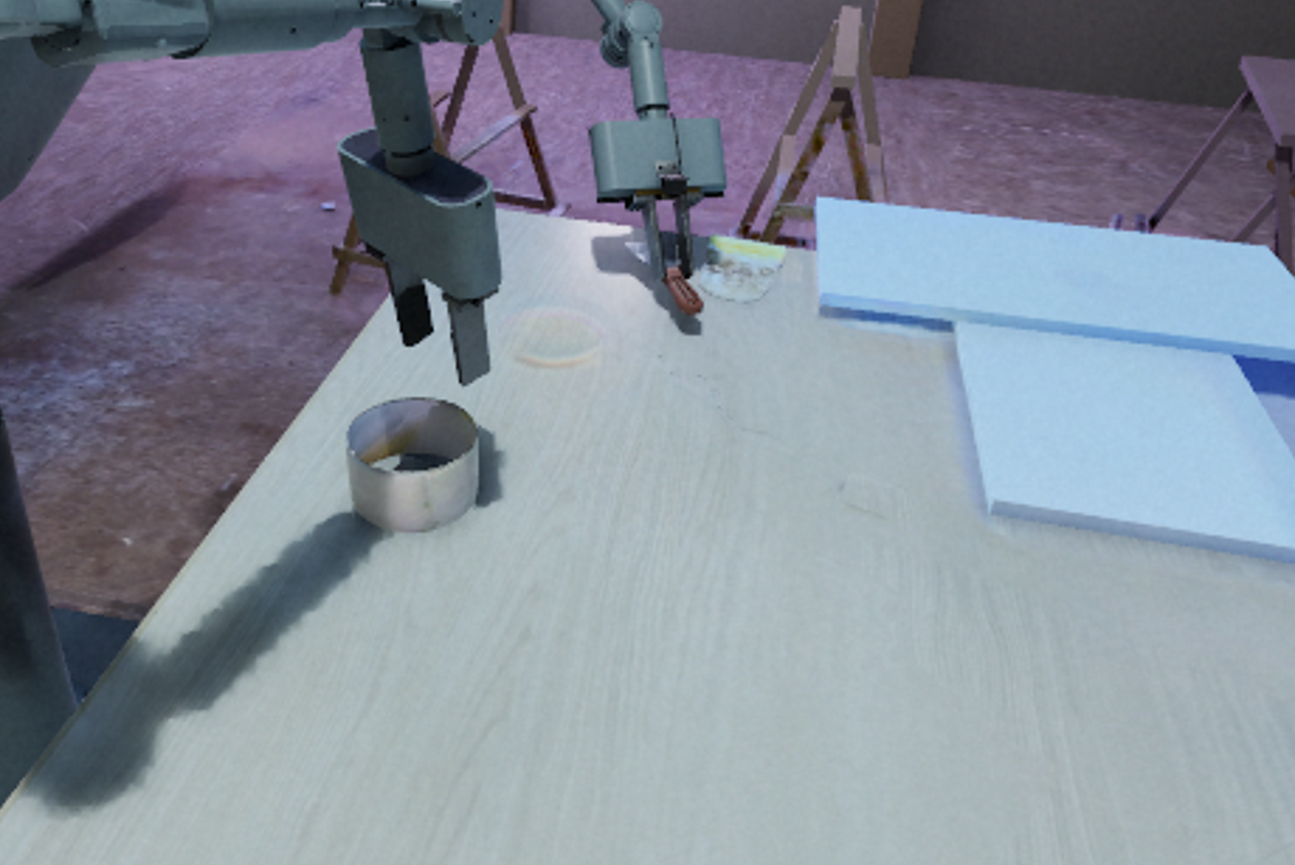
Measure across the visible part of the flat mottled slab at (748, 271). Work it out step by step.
Actual size ≈ 8.7 cm
Endpoints: (704, 264), (773, 276)
Size in pixels = √((773 − 704)² + (276 − 264)²) = 70 px
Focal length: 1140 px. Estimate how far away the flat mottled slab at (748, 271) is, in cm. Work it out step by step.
Depth = focal length × actual size ÷ size in pixels = 1140 × 8.7 ÷ 70 = 141.7 cm
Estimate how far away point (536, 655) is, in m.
0.848
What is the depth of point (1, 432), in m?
1.227
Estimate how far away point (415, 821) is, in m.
0.720
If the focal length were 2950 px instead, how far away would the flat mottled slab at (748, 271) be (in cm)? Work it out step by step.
Depth = focal length × actual size ÷ size in pixels = 2950 × 8.7 ÷ 70 = 366.6 cm
